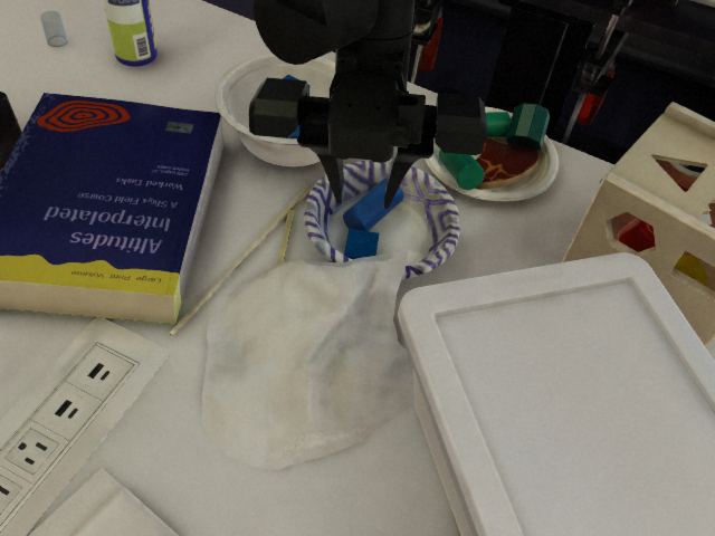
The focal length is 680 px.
- please estimate depth for the green cylinder at (470, 178)
A) 0.404 m
B) 0.695 m
- B
- Between the lidded plastic storage bin at (449, 481) and the blue spray bottle at (135, 44), which is nearer the lens?
A) the lidded plastic storage bin
B) the blue spray bottle
- A
- Distance between the white power strip at (40, 474) and the blue book at (75, 190) please
A) 0.116 m
B) 0.254 m
C) 0.053 m
- B
- Which one is more in the foreground, point (264, 235) or the crumpled paper towel at (294, 373)?
A) point (264, 235)
B) the crumpled paper towel at (294, 373)
- B
- Identify whichever of the blue book at (75, 190) and the plate at (518, 190) lies farther from the camera.
A) the plate
B) the blue book
- A
- Give the depth of the white power strip at (40, 474) relative to the camera.
A) 0.500 m
B) 0.290 m
- A
- Of point (499, 170) and point (439, 117), which has the smaller depth?
A) point (439, 117)
B) point (499, 170)
- A
